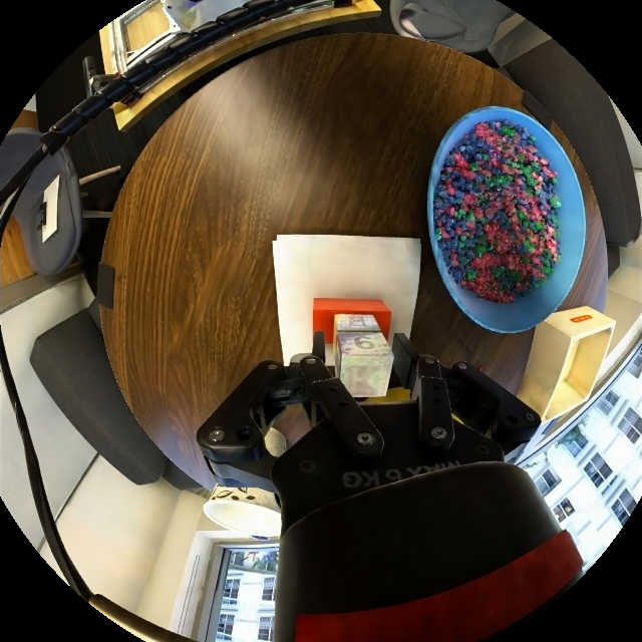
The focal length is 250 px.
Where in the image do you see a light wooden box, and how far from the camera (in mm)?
[566,370], 258 mm

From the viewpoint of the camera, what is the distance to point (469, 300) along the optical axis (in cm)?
16.9

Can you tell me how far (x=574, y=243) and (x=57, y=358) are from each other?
4.983 feet

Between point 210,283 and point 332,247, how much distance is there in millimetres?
114

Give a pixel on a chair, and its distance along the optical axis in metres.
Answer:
[61, 256], 0.712 metres

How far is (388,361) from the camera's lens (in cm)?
13.4

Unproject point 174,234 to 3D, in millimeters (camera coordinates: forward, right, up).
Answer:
(193, -134, 79)

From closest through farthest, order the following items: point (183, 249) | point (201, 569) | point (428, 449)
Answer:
point (428, 449) → point (183, 249) → point (201, 569)

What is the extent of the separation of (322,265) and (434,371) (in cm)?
12.8

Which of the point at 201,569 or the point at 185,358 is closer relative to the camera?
the point at 185,358

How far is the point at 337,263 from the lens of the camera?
20.4 cm

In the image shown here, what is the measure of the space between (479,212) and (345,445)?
0.608ft

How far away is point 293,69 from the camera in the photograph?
13.8 centimetres

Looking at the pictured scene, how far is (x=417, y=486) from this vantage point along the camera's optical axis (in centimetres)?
3.6

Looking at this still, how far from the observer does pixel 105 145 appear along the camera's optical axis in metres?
0.899

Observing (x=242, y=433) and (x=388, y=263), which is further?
(x=388, y=263)

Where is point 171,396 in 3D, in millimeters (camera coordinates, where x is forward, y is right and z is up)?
(263, -185, -93)

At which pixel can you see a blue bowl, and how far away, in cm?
(534, 305), 16.7 cm

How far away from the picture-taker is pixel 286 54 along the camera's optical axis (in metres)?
0.131

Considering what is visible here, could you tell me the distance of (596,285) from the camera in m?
0.211
